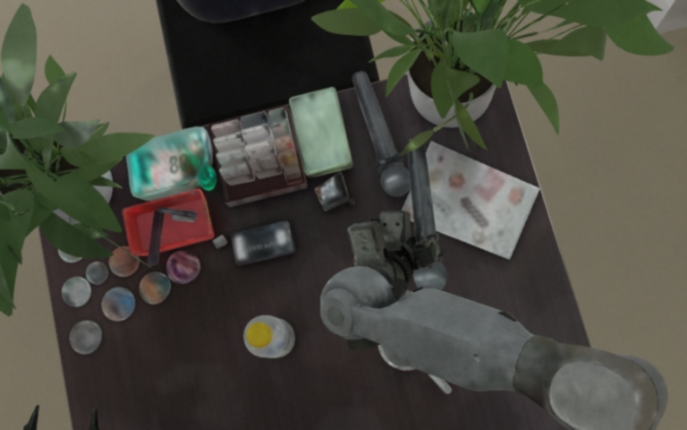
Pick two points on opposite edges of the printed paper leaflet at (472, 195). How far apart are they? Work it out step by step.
Physical size: about 14.2 cm
Edges: (454, 238), (485, 165)
Apparent size = sqrt((485 - 454)^2 + (238 - 165)^2) = 79 px
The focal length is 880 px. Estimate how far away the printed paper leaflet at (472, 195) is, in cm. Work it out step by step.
Distance = focal length * physical size / apparent size = 880 * 14.2 / 79 = 158.2 cm
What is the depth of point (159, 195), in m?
1.580
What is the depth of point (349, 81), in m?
1.910
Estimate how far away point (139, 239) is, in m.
1.587
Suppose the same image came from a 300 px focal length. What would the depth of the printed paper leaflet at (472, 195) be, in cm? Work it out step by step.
Distance = focal length * physical size / apparent size = 300 * 14.2 / 79 = 53.9 cm
